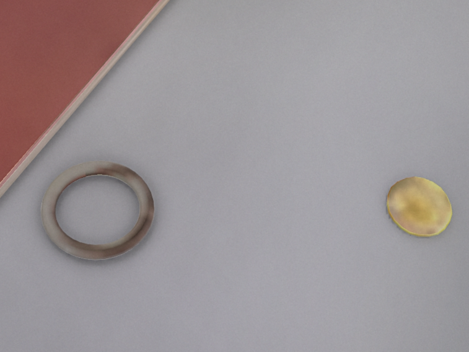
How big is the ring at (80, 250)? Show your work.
Physical size: about 7.4 cm
Edges: (60, 247), (135, 172)
Apparent size = sqrt((135 - 60)^2 + (247 - 172)^2) = 106 px
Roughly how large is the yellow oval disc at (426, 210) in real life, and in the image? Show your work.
Physical size: about 4.4 cm
Edges: (387, 194), (450, 220)
Apparent size = sqrt((450 - 387)^2 + (220 - 194)^2) = 68 px
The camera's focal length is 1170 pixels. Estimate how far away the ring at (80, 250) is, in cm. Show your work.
Depth = focal length * physical size / apparent size = 1170 * 7.4 / 106 = 81.7 cm
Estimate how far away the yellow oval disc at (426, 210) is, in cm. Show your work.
Depth = focal length * physical size / apparent size = 1170 * 4.4 / 68 = 75.7 cm
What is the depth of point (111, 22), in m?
0.85
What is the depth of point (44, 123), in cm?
80.0
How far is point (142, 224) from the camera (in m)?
0.76
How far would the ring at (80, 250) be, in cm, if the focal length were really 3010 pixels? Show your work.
Depth = focal length * physical size / apparent size = 3010 * 7.4 / 106 = 210.1 cm
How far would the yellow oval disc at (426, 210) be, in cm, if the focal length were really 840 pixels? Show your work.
Depth = focal length * physical size / apparent size = 840 * 4.4 / 68 = 54.4 cm
